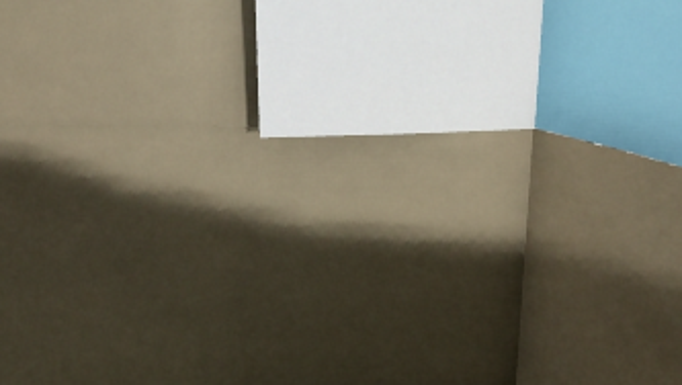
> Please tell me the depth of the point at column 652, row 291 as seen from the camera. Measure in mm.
111
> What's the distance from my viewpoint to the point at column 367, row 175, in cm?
12
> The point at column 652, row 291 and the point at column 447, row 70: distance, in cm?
3
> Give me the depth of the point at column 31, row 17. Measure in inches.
5
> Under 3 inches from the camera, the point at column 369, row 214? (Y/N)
N
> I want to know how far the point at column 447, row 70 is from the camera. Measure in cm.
11
